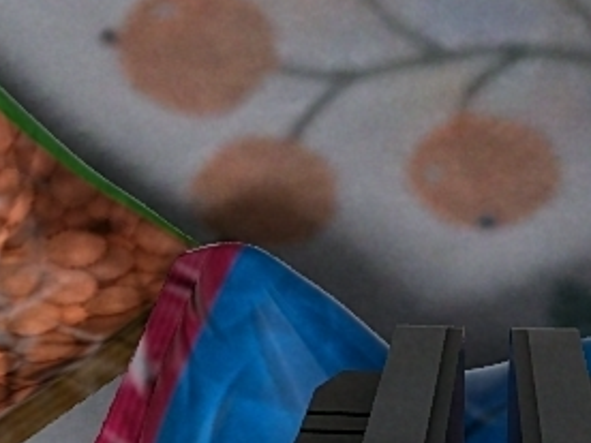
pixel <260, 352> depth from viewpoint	21.4 centimeters
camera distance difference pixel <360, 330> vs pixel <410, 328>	6.5 centimeters
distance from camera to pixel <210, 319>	21.7 centimeters
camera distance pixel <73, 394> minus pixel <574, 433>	11.7 centimeters
